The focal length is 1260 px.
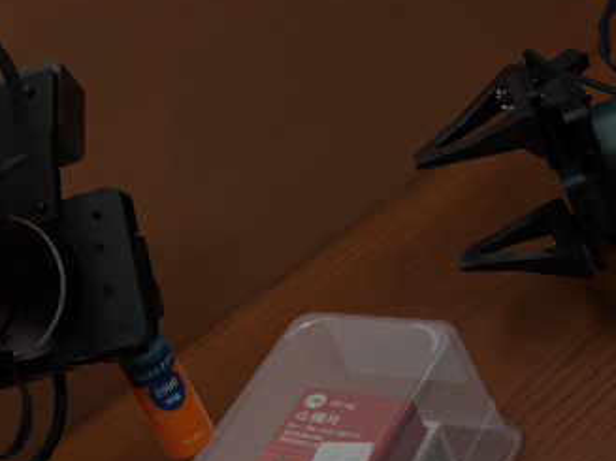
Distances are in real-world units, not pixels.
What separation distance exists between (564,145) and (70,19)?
0.339 meters

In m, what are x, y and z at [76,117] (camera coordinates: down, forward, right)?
(-0.049, 0.537, -0.099)

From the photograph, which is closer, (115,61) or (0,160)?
(0,160)

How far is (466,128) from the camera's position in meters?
0.780

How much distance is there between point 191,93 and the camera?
924 mm

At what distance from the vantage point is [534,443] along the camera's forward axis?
2.528ft

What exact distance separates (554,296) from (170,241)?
281 millimetres

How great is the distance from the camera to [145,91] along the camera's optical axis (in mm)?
903

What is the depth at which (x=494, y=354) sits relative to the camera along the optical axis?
0.849 m

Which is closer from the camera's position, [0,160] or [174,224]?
[0,160]

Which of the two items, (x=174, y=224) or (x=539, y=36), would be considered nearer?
(x=174, y=224)

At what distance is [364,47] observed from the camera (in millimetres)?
999

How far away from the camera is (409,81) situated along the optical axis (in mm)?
1031

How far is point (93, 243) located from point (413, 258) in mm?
496

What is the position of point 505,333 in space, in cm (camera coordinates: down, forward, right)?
(7.0, 86.2, 13.2)

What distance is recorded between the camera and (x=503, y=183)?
1013mm

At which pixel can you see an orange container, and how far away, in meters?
(174,401), 0.613 meters

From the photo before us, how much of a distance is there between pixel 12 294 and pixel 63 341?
0.061 metres
